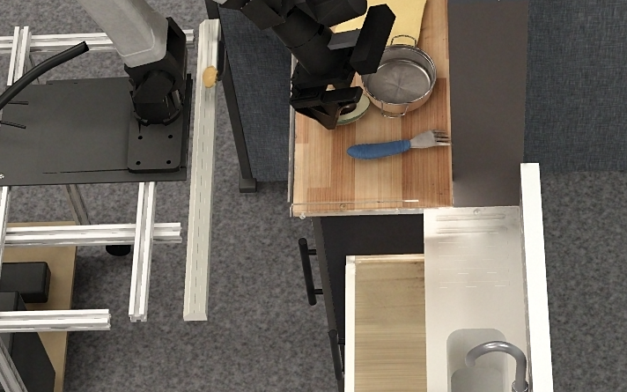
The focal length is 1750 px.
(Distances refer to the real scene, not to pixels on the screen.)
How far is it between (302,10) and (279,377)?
2.787 ft

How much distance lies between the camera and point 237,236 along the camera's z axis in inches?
115.50

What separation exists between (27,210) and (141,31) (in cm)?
91.8

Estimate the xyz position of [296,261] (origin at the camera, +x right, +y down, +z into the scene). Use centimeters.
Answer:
(-2.8, 10.8, 289.9)

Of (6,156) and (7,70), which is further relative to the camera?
(7,70)

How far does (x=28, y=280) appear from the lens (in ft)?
9.106

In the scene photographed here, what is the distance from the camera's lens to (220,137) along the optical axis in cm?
304.4

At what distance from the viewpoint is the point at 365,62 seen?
211.5 cm

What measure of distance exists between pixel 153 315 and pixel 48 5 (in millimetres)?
699

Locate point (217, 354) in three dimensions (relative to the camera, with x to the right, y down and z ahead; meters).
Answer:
(-0.154, 0.255, 2.817)

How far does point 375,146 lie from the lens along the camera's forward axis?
226.9 cm

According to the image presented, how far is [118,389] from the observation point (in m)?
2.798

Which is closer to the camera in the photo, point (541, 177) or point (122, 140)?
point (122, 140)

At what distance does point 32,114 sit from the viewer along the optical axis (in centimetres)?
235.0

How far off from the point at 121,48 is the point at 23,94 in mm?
250

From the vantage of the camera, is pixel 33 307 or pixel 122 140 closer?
pixel 122 140

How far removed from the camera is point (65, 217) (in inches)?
117.42

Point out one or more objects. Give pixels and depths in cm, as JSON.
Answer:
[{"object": "wood-grain panel", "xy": [350, 367], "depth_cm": 224.6}, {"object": "blue-handled utensil", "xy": [390, 149], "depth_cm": 226.8}, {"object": "silver pot", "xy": [410, 69], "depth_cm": 234.4}]
